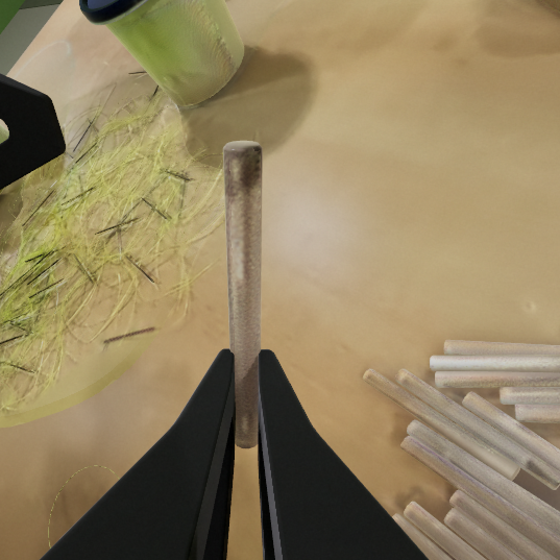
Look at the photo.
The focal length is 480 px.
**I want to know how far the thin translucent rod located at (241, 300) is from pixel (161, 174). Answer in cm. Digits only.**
31.2

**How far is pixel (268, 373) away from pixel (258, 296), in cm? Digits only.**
1.5

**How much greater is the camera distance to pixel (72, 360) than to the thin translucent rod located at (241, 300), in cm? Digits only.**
23.0

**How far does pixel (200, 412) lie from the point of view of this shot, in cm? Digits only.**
7.8

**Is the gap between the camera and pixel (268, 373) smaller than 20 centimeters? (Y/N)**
Y

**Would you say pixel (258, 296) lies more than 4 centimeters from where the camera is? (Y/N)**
Y

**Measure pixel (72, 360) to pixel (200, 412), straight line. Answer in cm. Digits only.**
28.3

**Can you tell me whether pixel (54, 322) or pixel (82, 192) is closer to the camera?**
pixel (54, 322)

